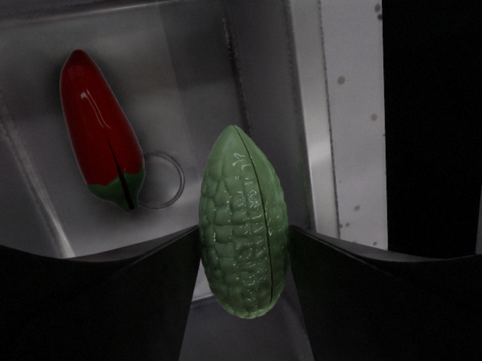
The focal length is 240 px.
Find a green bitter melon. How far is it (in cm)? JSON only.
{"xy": [239, 213], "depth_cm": 9.1}
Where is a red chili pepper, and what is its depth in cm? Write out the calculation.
Pixel: (84, 95)
Endpoints: (70, 53), (130, 212)
Size in the image = √((130 − 70)² + (212 − 53)²) = 170 px
Physical size ≈ 8.6 cm
Distance from the camera = focal length × physical size / size in the image = 240 × 8.6 / 170 = 12.1 cm
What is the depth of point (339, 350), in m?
0.061
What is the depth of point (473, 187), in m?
0.358
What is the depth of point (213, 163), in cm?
9.5
